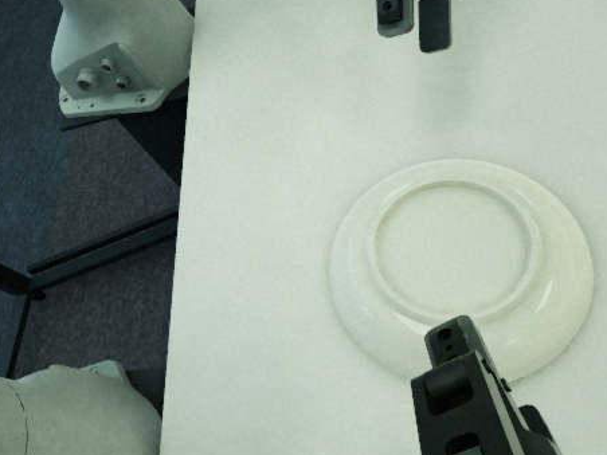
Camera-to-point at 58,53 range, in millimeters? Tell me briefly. 572 millimetres, roughly.
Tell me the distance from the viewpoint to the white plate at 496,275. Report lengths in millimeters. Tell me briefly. Around 331 millimetres.
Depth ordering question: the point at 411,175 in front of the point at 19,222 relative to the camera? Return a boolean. True
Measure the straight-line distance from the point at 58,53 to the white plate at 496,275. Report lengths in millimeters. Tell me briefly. It's about 551 millimetres.
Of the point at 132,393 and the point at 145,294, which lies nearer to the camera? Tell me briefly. Going with the point at 132,393.
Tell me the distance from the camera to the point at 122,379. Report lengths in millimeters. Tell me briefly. I'd estimate 421 millimetres.
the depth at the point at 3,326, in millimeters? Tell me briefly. Depth: 1459 millimetres.
